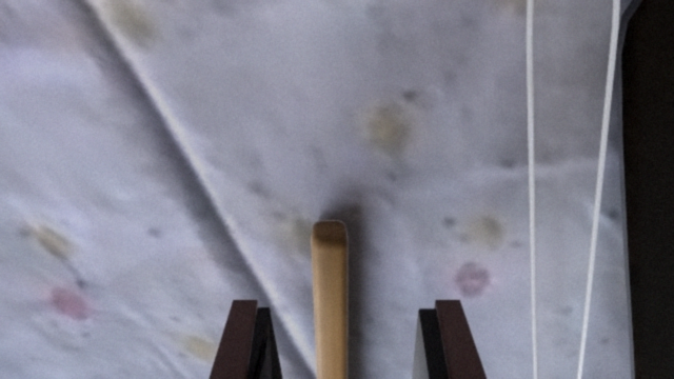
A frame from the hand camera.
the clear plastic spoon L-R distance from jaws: Right: 1.3 in.
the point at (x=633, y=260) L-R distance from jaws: Right: 2.1 in.
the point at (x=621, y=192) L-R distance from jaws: Right: 1.9 in.
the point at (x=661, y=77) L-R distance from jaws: Right: 2.0 in.
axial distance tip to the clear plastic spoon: 0.6 in.
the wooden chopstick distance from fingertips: 0.8 in.
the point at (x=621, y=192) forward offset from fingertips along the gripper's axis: 0.6 in.
